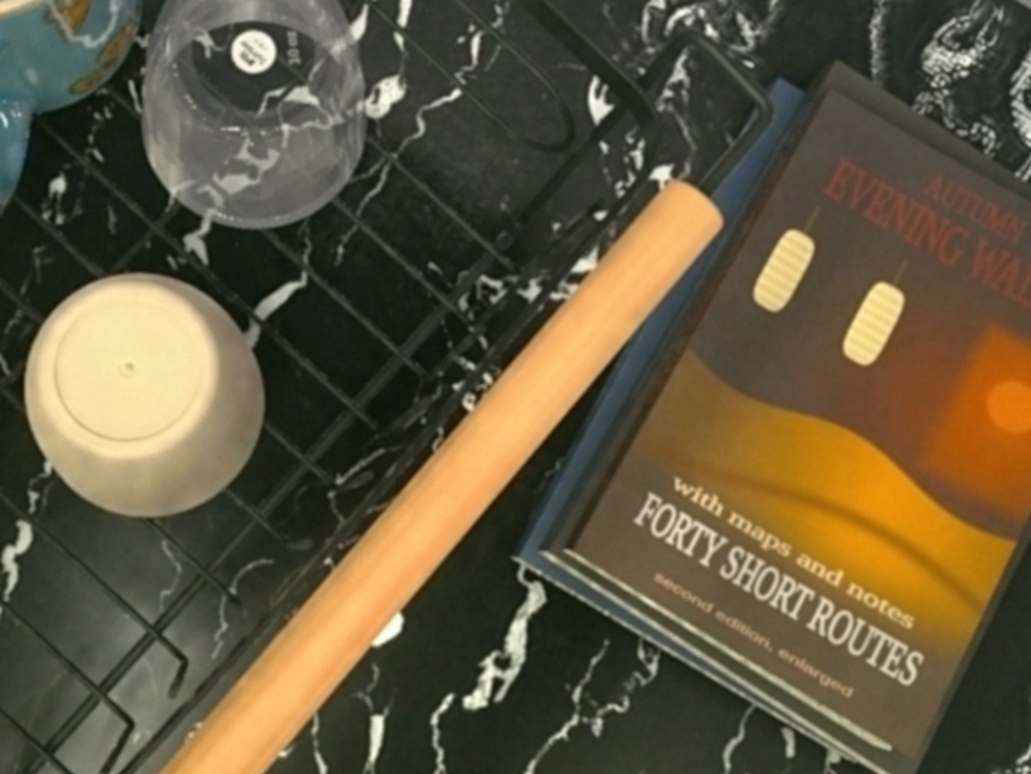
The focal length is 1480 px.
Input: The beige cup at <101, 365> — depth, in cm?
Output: 42.3 centimetres
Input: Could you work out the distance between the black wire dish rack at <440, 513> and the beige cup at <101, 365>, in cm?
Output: 12.0 centimetres
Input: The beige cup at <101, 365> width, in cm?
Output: 7.1 centimetres
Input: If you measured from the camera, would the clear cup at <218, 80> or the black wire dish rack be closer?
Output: the black wire dish rack
